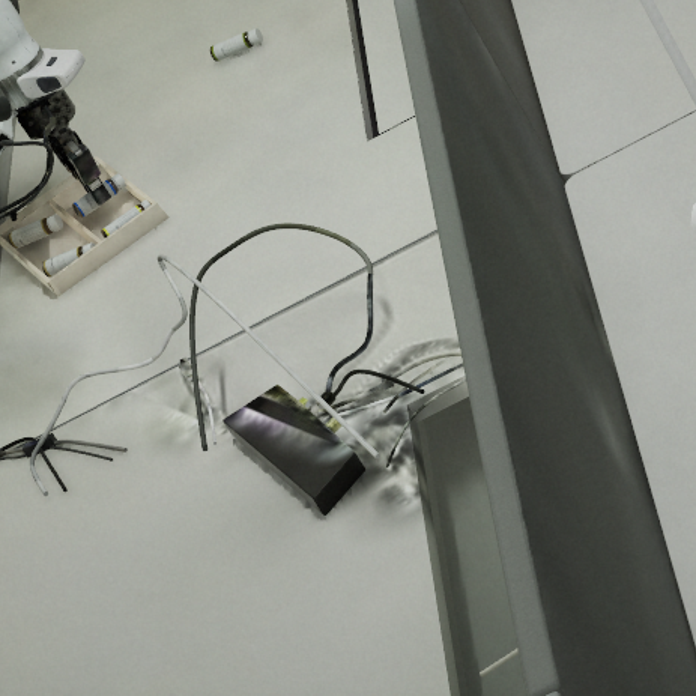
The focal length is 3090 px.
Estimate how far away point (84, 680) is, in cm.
318.6
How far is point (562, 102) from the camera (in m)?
3.75
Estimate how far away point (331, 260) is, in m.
3.72
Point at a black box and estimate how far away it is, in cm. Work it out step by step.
Pixel: (328, 466)
Edges: (272, 470), (318, 418)
Size in the image = √((318 - 272)² + (470 - 418)²) = 69 px
True size ≈ 7.6 cm
Depth = focal length × true size / size in the image = 3090 × 7.6 / 69 = 340.3 cm
